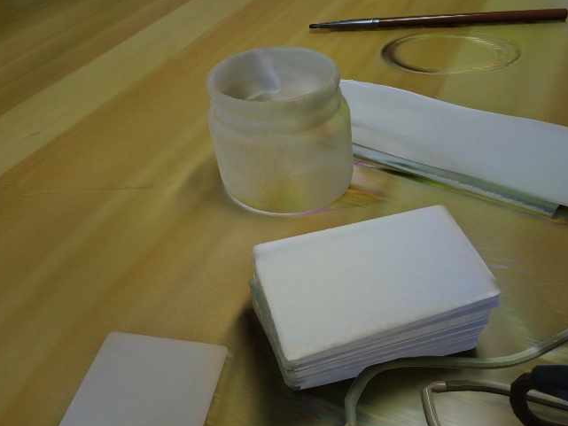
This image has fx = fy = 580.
how far away is the thin brush @ (457,18) from the camera in this shot
Round it. Tell me briefly.
Its depth is about 0.35 metres.

What distance separates the frosted jar @ (282,120) from the camera? Round it. Tell me briefly.
Depth: 0.20 metres.

Which is farther away in this picture, the white cloth @ (452,137) or the surface at (431,245)? Tell me briefly.
The white cloth @ (452,137) is deeper.

From where this photo was taken, how far away is the surface at (433,318)? Round it. Tell me briefly.
0.15 metres or so.

